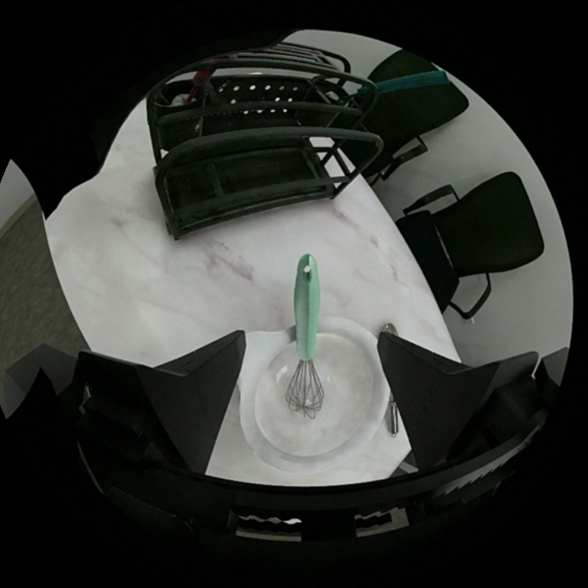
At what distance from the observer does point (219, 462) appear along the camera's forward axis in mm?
291

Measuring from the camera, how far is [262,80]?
0.217 meters

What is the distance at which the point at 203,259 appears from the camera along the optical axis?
1.104ft

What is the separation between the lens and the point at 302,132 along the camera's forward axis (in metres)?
0.192

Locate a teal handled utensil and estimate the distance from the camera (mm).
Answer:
(395, 83), 194 mm

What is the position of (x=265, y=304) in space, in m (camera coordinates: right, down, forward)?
(-0.049, 0.018, 0.365)

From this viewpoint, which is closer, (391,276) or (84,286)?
(84,286)

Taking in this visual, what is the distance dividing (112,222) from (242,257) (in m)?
0.262

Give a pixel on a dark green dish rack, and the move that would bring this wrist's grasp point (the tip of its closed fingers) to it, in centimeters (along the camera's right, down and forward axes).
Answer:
[200, 143], offset (-9.4, -16.2, 4.0)

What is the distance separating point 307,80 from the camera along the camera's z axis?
23.7cm

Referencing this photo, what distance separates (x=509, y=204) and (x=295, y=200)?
1.073 metres

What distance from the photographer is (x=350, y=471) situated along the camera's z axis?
0.378 m

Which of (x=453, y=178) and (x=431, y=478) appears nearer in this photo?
(x=431, y=478)

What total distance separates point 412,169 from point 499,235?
0.635 metres

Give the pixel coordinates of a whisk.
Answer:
(305, 310)

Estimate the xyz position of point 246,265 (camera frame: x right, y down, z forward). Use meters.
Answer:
(-0.081, -0.049, 0.363)

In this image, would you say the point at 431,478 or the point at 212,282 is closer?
the point at 431,478

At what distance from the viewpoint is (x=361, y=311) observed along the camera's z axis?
436mm

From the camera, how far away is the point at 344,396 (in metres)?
0.336

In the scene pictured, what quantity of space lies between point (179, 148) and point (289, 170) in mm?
313
